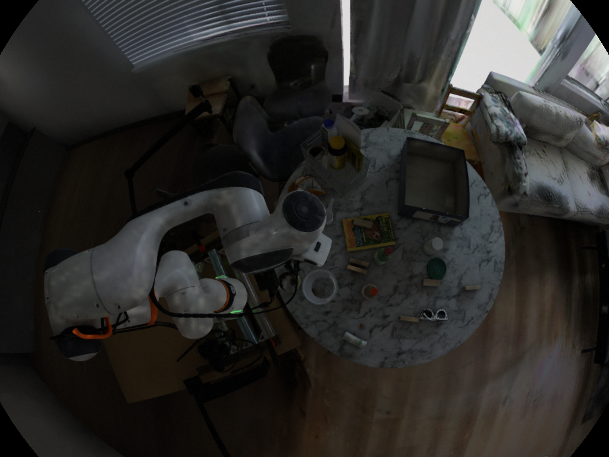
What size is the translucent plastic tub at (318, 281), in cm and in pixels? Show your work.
Actual span ≈ 11.5 cm
Edge pixels: (319, 269), (319, 304)
Span in pixels = 304 - 269 = 35 px
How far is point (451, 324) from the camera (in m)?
0.779
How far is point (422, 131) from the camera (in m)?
1.401
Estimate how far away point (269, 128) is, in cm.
141.6
